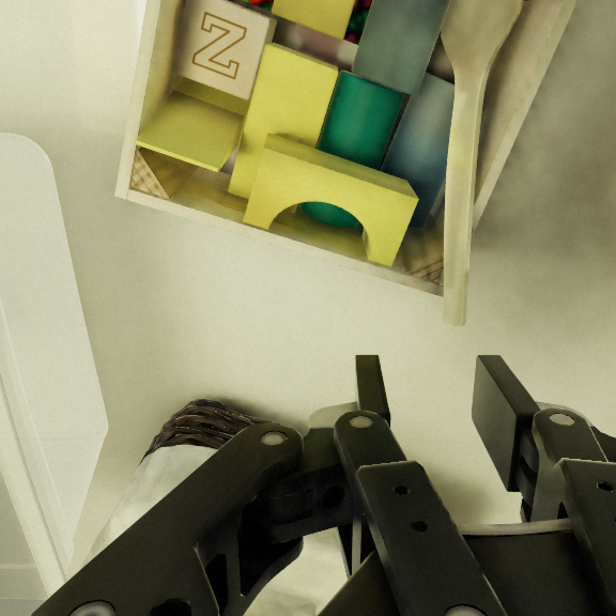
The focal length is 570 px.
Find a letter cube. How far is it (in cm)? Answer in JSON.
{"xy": [213, 56], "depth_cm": 21.4}
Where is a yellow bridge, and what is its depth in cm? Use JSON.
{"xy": [354, 193], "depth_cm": 21.2}
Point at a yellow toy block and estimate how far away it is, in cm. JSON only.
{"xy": [281, 109], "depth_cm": 22.5}
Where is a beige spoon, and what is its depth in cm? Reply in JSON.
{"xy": [475, 49], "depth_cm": 22.8}
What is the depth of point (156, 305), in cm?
29.5
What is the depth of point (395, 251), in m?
0.22
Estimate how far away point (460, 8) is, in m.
0.24
